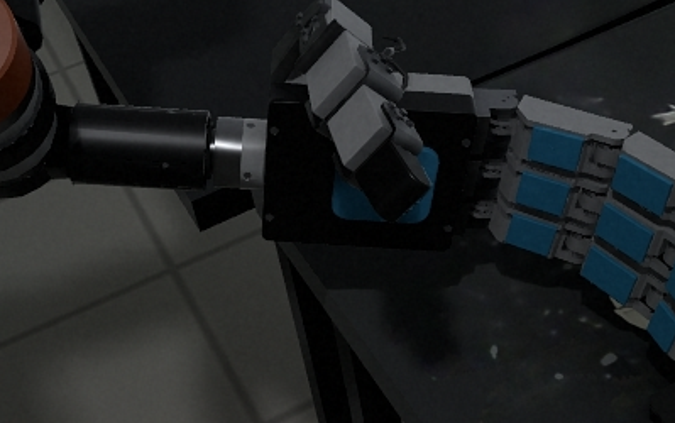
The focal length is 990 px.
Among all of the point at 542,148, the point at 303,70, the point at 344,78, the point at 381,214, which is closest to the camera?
the point at 381,214

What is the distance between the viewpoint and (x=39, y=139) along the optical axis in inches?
20.22

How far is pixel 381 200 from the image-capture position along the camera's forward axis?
1.402ft

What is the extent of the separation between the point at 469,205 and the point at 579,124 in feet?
0.264

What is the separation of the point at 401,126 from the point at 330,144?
0.110 meters

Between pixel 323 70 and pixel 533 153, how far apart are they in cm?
13.4

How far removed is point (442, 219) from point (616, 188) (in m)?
0.099

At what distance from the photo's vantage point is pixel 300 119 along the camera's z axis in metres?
0.534

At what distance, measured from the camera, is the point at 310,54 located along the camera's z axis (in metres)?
0.508

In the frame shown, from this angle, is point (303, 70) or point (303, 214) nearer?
point (303, 70)

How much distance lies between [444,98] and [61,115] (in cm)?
21.7

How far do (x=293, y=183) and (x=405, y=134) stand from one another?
0.455 feet

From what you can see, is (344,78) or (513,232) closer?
(344,78)

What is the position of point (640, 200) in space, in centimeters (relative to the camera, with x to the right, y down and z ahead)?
(15.8, -0.6, 52.9)

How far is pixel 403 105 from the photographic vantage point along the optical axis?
53.3 centimetres

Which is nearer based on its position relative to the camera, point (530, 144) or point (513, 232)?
point (530, 144)

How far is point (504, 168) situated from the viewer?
1.896 ft

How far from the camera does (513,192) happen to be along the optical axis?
22.67 inches

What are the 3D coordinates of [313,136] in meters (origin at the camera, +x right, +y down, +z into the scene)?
(-0.013, -0.041, 0.541)

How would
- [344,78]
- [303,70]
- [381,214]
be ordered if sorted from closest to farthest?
1. [381,214]
2. [344,78]
3. [303,70]

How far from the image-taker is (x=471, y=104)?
541 millimetres

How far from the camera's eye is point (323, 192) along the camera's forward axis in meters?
0.567

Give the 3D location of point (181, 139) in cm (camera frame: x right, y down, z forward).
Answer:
(-8.7, -4.0, 54.7)
